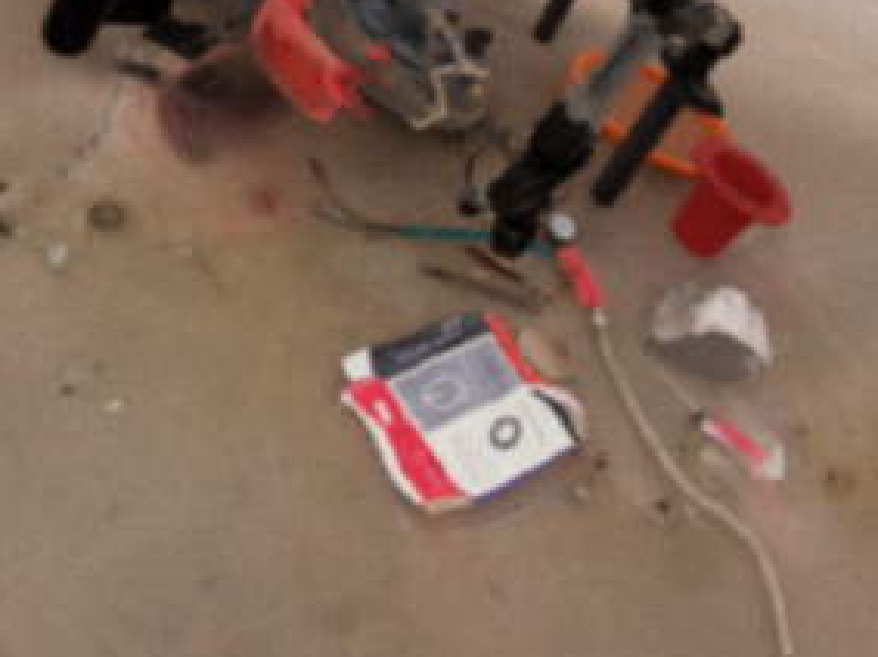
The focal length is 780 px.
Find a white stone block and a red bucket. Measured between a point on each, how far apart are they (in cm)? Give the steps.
White stone block: pixel (696, 330), depth ≈ 130.7 cm
Red bucket: pixel (702, 224), depth ≈ 155.3 cm
Offset in the image plane ≈ 24.3 cm
Depth offset = 155.3 - 130.7 = 24.6 cm
Straight-line distance = √(offset in the image plane² + depth offset²) = √(24.3² + 24.6²) = 34.6 cm
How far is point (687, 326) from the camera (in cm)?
132.2
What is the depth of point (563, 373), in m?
1.238
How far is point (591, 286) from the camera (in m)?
1.354
